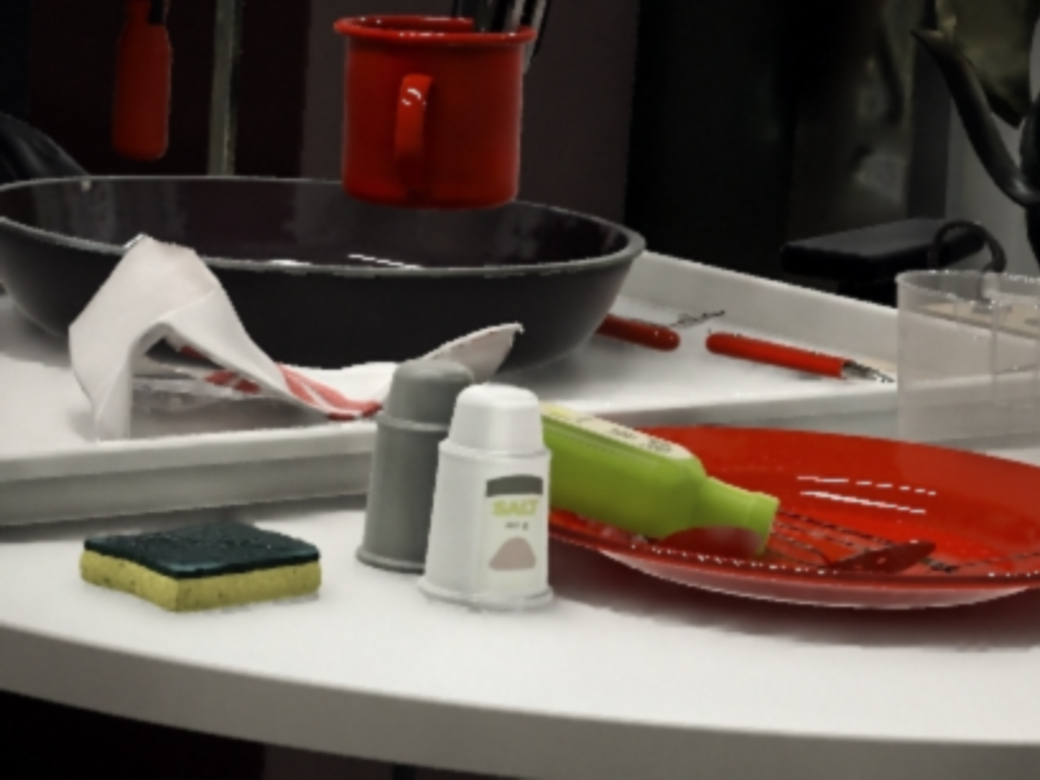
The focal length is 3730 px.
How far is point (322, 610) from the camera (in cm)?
124.3
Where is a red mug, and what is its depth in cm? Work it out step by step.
Position in the image: (404, 82)
Opposite edges: (344, 109), (519, 117)
Size in the image = √((519 - 344)² + (117 - 109)²) = 175 px
True size ≈ 8.0 cm
Distance = focal length · true size / size in the image = 3730 · 8.0 / 175 = 170.5 cm
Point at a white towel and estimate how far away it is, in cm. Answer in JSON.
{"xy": [182, 302], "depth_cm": 146.6}
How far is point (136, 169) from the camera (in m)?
2.930
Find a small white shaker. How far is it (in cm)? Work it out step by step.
Position in the image: (470, 521)
Opposite edges: (485, 385), (485, 609)
Size in the image = 609 - 385 = 224 px
True size ≈ 7.6 cm
Distance = focal length · true size / size in the image = 3730 · 7.6 / 224 = 126.6 cm
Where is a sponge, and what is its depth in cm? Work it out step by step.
Position in the image: (205, 577)
Opposite edges: (87, 582), (318, 551)
Size in the image = √((318 - 87)² + (582 - 551)²) = 233 px
True size ≈ 7.8 cm
Distance = focal length · true size / size in the image = 3730 · 7.8 / 233 = 124.9 cm
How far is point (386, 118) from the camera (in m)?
1.675
